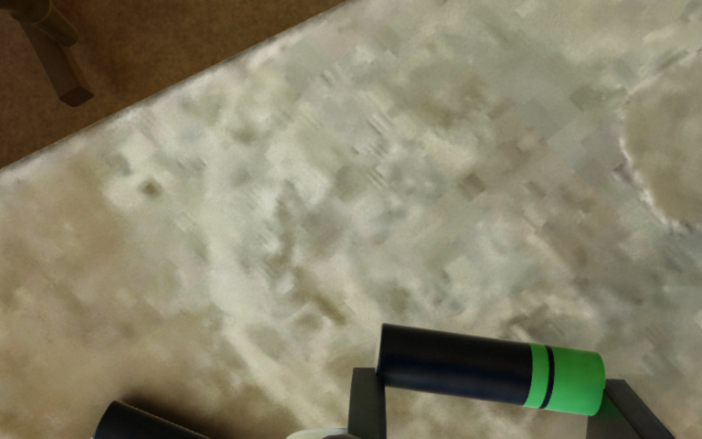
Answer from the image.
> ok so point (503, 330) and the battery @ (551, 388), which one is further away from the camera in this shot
point (503, 330)
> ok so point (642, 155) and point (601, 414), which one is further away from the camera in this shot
point (642, 155)
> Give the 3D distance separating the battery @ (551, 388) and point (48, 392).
approx. 13.2 centimetres
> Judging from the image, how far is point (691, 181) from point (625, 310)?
approx. 3.8 centimetres
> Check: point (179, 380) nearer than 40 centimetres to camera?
yes
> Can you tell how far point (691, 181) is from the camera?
approx. 18.7 centimetres
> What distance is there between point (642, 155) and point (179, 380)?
approx. 13.6 centimetres
